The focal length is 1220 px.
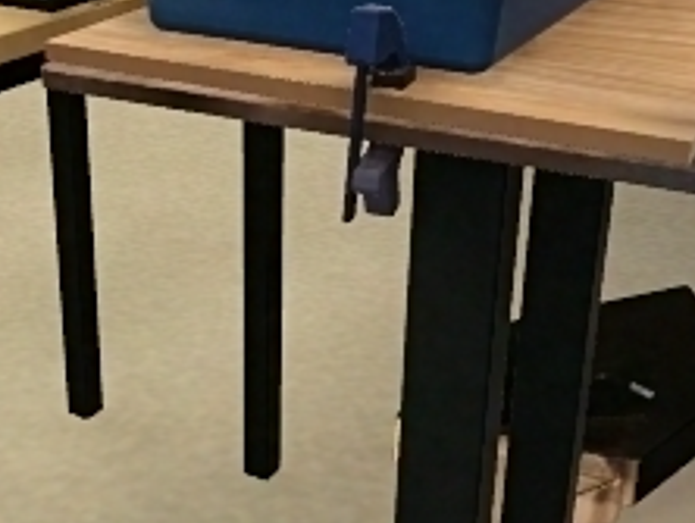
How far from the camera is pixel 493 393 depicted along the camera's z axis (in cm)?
81.5

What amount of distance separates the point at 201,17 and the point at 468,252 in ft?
0.72

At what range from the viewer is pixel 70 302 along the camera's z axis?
159.5cm

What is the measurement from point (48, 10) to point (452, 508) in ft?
1.60

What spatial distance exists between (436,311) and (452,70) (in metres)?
0.17

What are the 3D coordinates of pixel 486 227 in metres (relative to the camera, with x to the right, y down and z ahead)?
(0.085, -0.021, 0.755)

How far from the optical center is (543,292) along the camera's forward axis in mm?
1059

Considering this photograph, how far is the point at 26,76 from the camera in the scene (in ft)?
3.25

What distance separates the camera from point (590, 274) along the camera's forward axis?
1034 mm

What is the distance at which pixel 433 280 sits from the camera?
2.576 feet

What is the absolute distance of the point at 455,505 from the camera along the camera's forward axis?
0.84 m

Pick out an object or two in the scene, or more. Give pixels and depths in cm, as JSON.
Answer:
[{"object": "blue clamp", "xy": [383, 51], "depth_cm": 64.4}]

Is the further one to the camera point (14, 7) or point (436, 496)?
point (14, 7)

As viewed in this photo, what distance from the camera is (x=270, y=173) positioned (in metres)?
1.38

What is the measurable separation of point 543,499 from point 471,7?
1.946 ft

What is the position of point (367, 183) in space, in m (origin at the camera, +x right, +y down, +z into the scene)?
(0.011, -0.042, 0.653)
